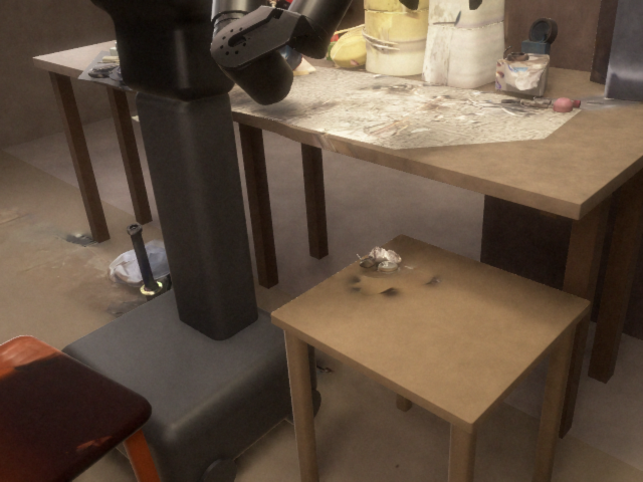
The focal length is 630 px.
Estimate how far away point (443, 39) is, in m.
1.525
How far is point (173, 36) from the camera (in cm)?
114.5
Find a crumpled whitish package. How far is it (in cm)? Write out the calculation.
Location: (518, 78)
Opposite edges: (496, 72), (548, 75)
Apparent span = √((548 − 496)² + (75 − 72)²) = 52 px
True span ≈ 11.8 cm
Depth = focal length × true span ÷ apparent span = 630 × 11.8 ÷ 52 = 143.0 cm
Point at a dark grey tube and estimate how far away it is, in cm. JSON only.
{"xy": [137, 237], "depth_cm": 184.6}
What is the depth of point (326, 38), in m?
0.899
